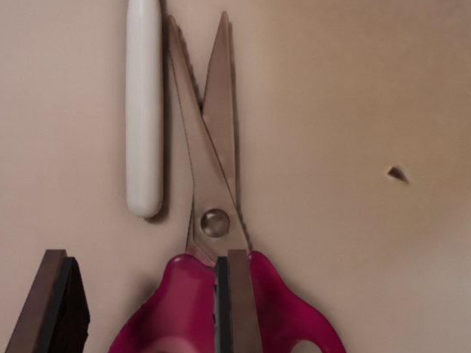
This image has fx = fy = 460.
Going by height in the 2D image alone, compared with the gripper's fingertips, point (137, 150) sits higher.
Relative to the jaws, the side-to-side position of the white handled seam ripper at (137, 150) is 0.007 metres left.
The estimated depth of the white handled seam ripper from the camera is 0.130 metres.
